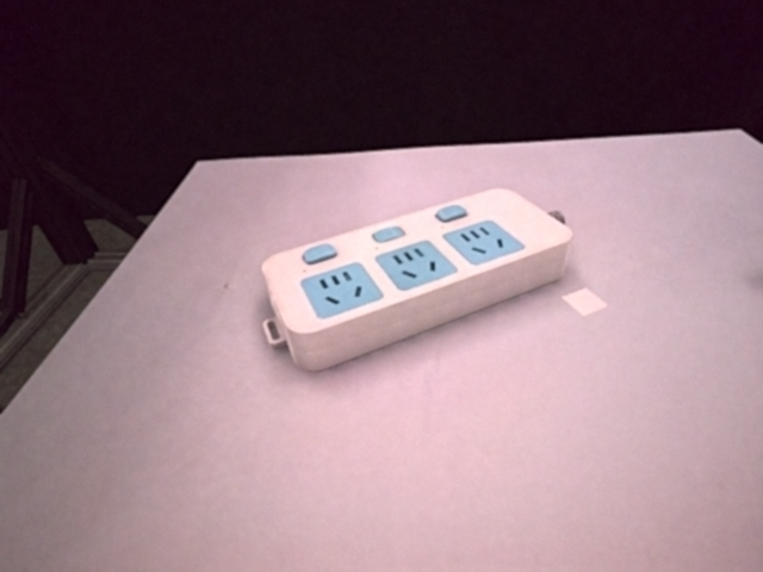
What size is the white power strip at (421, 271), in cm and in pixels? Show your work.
Real span ≈ 17.6 cm
Edges: (262, 324), (563, 224)
Apparent span = √((563 - 262)² + (324 - 224)²) = 317 px
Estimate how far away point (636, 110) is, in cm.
122.8
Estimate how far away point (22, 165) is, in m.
1.21
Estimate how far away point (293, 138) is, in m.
1.38
